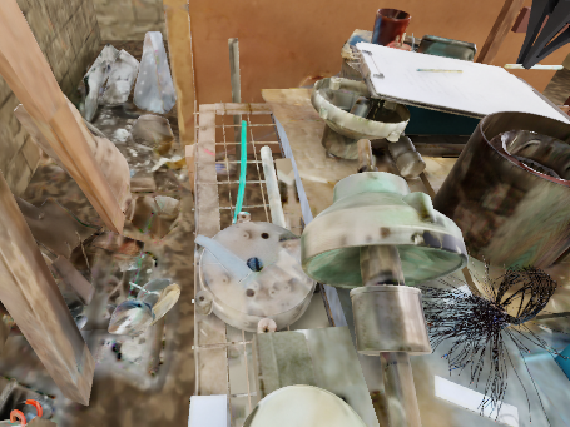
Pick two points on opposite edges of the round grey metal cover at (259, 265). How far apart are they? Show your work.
True size: about 14.7 cm
Edges: (237, 327), (275, 224)
Size in pixels = sqrt((275 - 237)^2 + (327 - 224)^2) = 110 px
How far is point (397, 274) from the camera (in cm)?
32.4
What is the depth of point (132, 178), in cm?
160.5
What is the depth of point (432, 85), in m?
0.56
